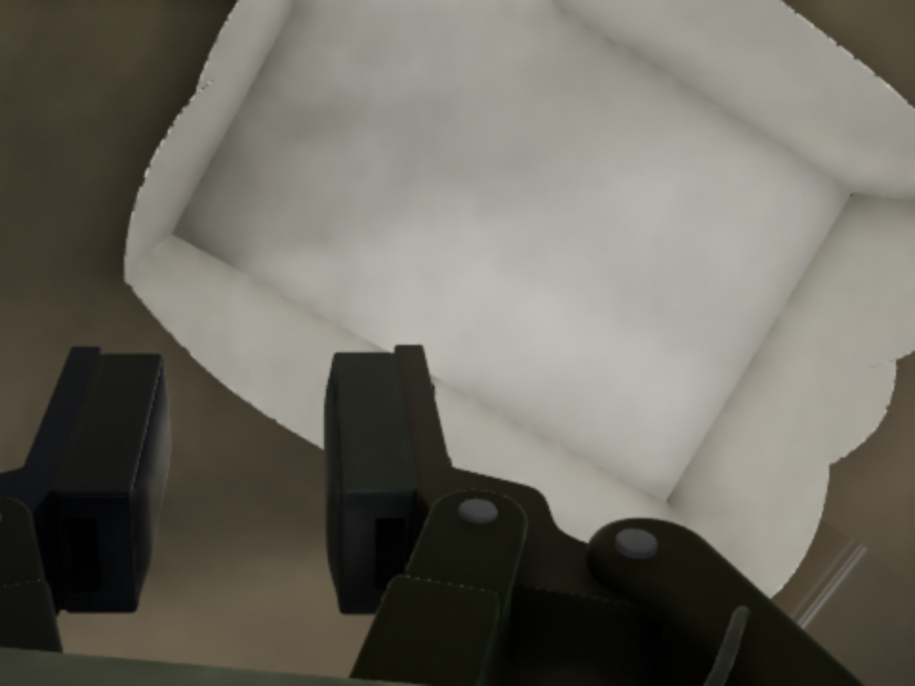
the surface at (x=851, y=262) offset left or right of the jaws:
14.0 centimetres to the right
Euclidean distance to the surface at (x=868, y=544) from fingertips:
19.9 centimetres
remaining gripper advance to the surface at (x=304, y=140):
8.8 centimetres
the surface at (x=304, y=140) up/down offset (gripper frame):
2.2 centimetres up
